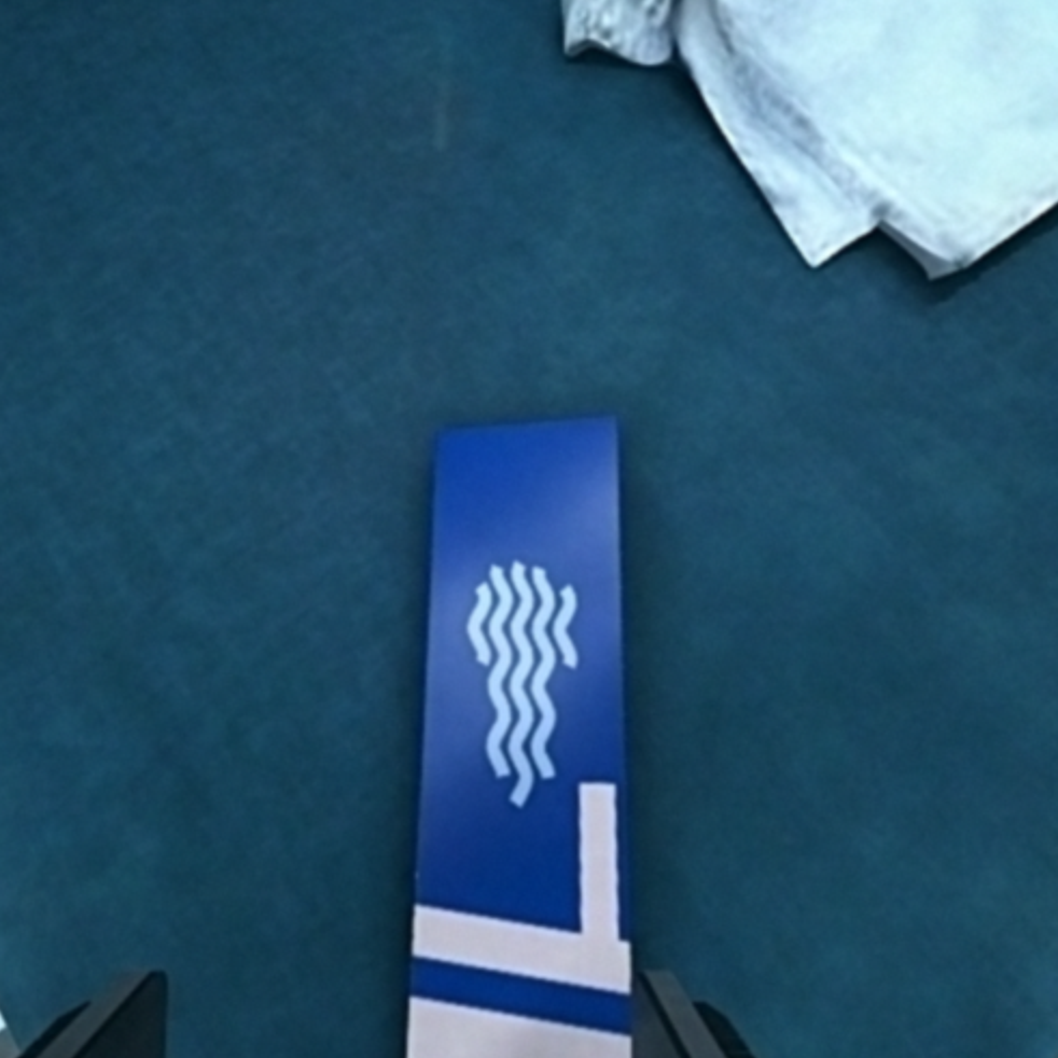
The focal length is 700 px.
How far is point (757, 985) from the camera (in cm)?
18.6
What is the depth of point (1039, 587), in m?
0.214
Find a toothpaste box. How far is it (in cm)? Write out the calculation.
Position in the image: (541, 1028)
Edge pixels: (418, 836), (627, 846)
Span in pixels = √((627 - 418)² + (846 - 836)²) = 209 px
Physical span ≈ 5.3 cm
Depth = focal length · physical span / span in pixels = 700 · 5.3 / 209 = 17.8 cm
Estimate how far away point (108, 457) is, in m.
0.228
